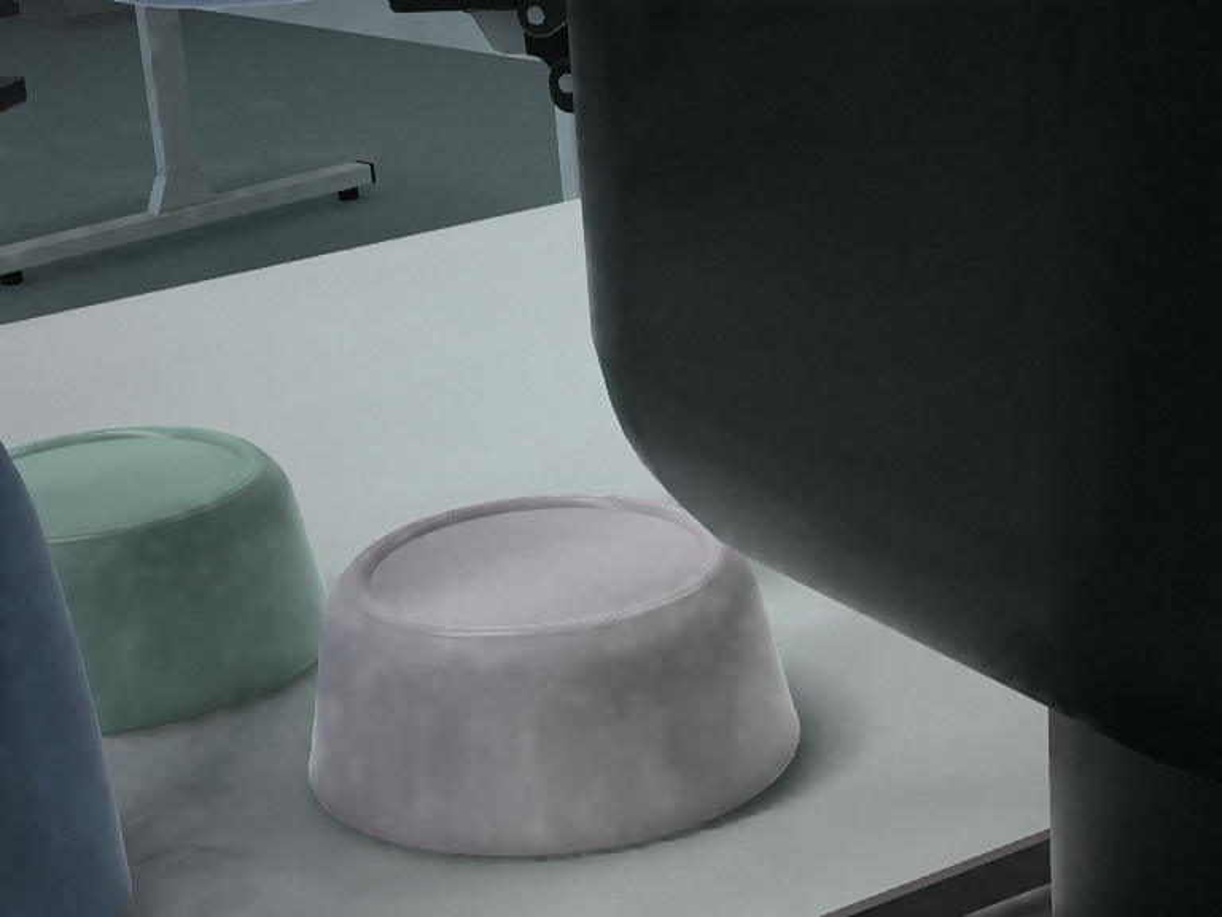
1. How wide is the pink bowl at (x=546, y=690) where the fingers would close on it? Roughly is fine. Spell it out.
eleven centimetres
